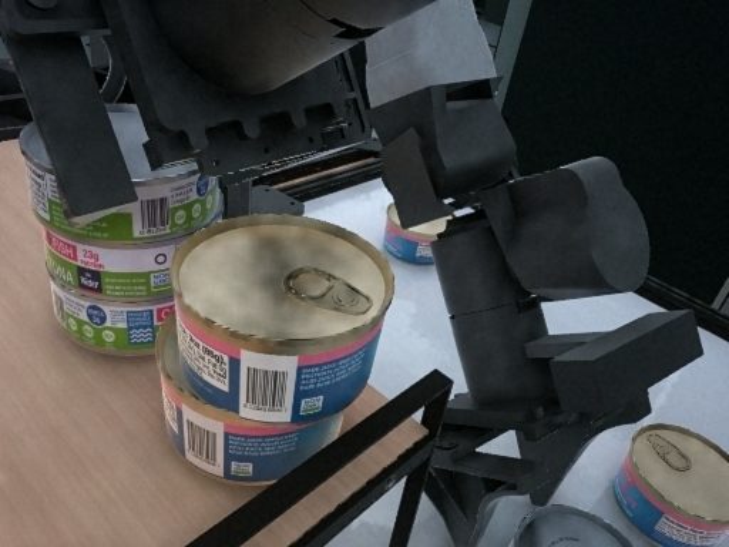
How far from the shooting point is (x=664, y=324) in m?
0.30

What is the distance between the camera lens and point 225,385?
21.2 cm

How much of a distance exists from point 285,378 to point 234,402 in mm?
24

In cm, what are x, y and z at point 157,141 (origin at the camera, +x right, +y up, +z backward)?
(-6.1, 3.9, -17.8)

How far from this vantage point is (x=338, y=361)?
21.1cm

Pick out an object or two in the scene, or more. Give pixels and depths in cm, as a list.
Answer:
- can (554, 509): 39.9 cm

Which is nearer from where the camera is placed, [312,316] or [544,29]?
[312,316]

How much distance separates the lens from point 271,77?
18.0cm

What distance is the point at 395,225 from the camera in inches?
26.45

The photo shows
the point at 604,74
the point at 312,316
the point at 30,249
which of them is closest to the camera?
the point at 312,316

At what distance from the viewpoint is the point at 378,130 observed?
366mm

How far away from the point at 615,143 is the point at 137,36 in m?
1.56

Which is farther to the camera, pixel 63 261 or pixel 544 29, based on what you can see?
pixel 544 29

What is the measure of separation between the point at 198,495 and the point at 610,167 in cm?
24.9

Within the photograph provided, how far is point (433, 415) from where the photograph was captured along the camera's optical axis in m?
0.28

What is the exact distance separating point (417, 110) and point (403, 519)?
0.23 m

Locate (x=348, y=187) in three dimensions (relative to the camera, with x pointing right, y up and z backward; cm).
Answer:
(-2.2, 11.8, -82.6)

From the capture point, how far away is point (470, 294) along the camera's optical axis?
352mm
